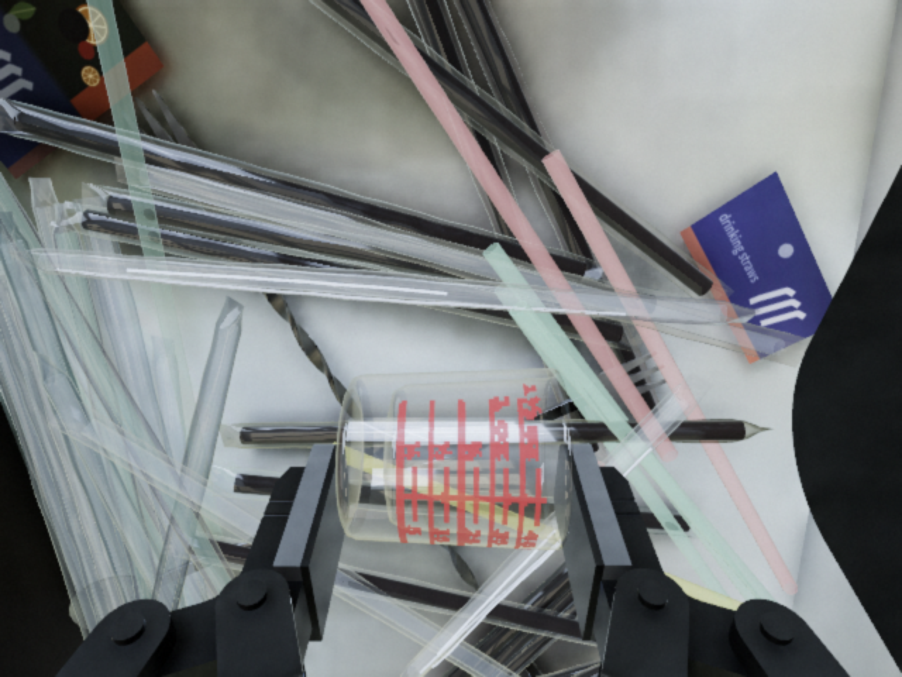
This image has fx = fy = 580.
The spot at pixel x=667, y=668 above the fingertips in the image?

no

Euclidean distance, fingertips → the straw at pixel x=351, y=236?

8.3 centimeters

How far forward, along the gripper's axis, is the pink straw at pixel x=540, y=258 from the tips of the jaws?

5.9 centimeters

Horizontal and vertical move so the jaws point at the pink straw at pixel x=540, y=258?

2.7 centimeters to the right / 3.4 centimeters up

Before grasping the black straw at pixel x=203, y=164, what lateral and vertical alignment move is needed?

7.4 centimeters to the left / 5.9 centimeters up

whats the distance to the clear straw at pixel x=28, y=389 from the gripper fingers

14.9 centimeters

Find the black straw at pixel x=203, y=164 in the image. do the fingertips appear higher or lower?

lower

